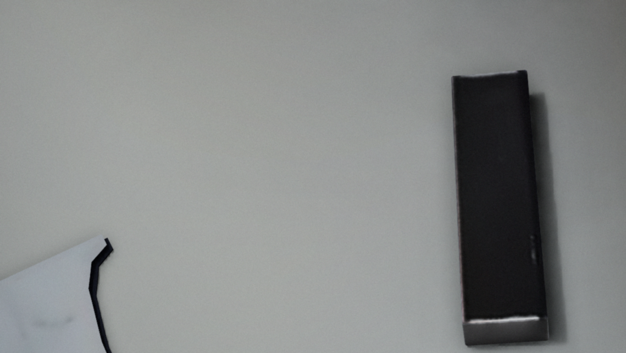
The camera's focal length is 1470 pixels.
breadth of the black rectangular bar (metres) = 0.041
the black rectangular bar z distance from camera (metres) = 0.756
